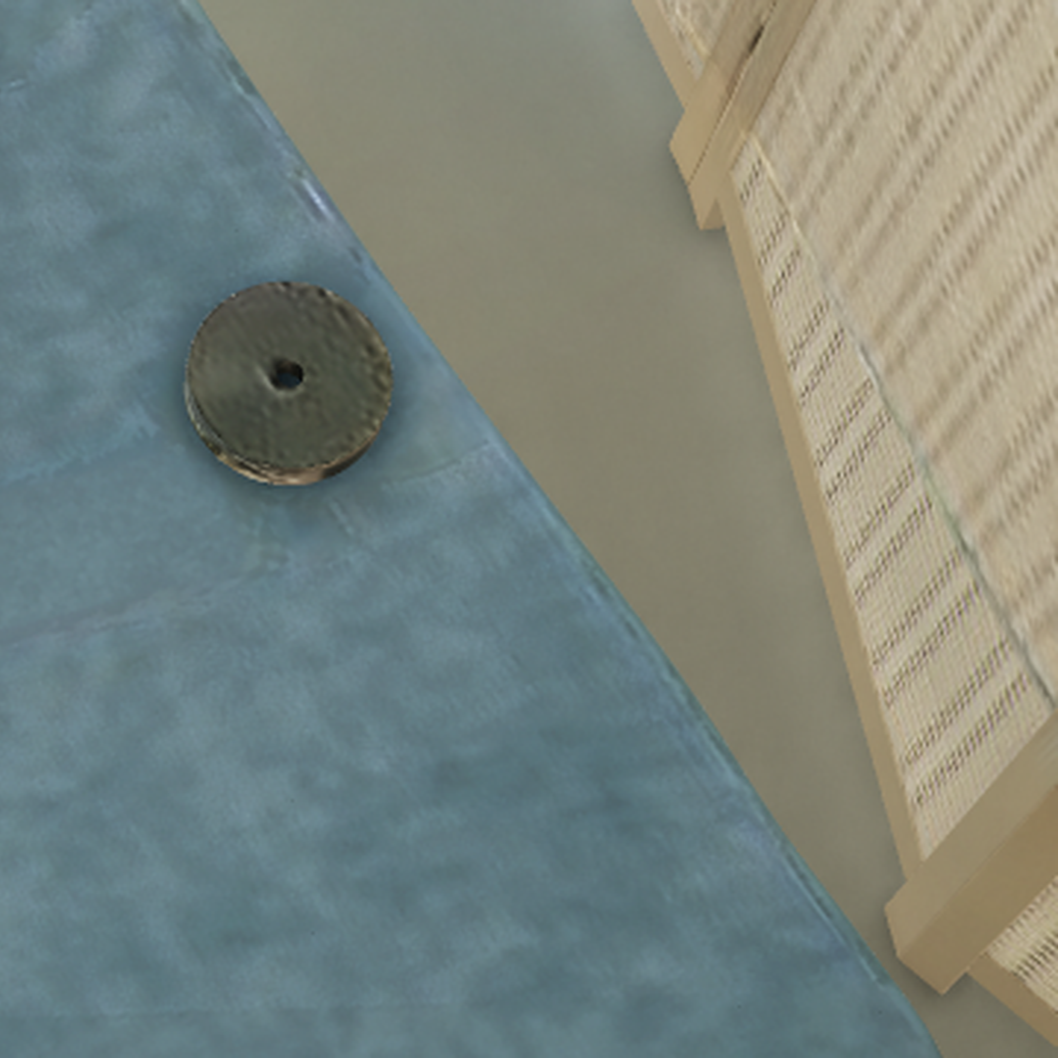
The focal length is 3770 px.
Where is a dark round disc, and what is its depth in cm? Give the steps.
Pixel: (312, 336)
Opposite edges: (185, 383), (393, 383)
Apparent size = 393 - 185 = 208 px
Actual size: about 8.2 cm
Depth = focal length * actual size / apparent size = 3770 * 8.2 / 208 = 148.6 cm
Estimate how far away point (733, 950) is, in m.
1.432
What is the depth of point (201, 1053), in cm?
140.0
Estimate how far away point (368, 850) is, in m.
1.434
